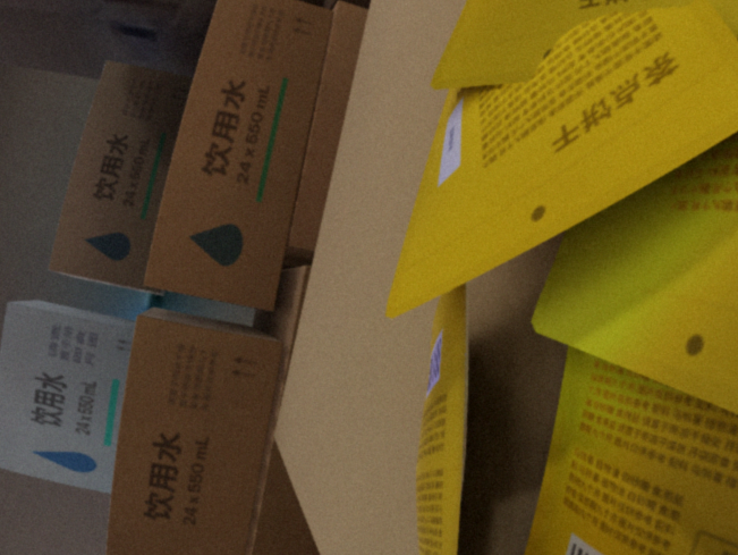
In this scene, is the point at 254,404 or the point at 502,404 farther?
the point at 254,404

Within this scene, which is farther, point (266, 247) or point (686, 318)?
point (266, 247)

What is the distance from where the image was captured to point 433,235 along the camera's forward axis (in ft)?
0.65

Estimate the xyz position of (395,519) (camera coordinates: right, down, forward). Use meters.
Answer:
(0.021, 0.165, 0.323)

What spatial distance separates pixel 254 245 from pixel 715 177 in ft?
2.42

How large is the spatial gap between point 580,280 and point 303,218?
699mm

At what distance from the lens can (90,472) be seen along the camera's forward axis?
1.10m

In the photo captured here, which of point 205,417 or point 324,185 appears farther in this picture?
point 324,185

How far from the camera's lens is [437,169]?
22.6 cm

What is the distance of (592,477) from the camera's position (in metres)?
0.17

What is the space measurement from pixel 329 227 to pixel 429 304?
0.32 metres

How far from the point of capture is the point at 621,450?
0.16m

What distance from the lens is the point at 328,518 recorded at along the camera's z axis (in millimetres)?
435

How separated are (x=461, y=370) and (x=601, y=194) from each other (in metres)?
0.09

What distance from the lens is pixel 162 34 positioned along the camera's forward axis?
1521 millimetres

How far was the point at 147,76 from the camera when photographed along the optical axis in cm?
130.5

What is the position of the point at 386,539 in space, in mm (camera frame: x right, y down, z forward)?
(16, 184, 326)

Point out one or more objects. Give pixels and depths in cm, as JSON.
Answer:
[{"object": "brown carton", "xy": [246, 161], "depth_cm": 79.8}]
